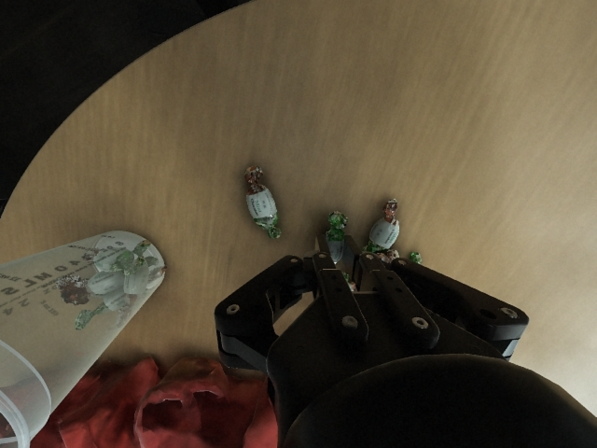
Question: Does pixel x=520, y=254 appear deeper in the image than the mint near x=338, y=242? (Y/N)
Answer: Y

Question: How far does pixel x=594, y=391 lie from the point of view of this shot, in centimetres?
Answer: 25.5 centimetres

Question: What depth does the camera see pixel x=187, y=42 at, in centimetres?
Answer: 13.3 centimetres

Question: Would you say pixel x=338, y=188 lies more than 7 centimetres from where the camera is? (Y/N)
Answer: Y

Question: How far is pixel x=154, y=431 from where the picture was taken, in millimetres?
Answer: 160 millimetres

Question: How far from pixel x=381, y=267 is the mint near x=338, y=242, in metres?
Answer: 0.050 metres

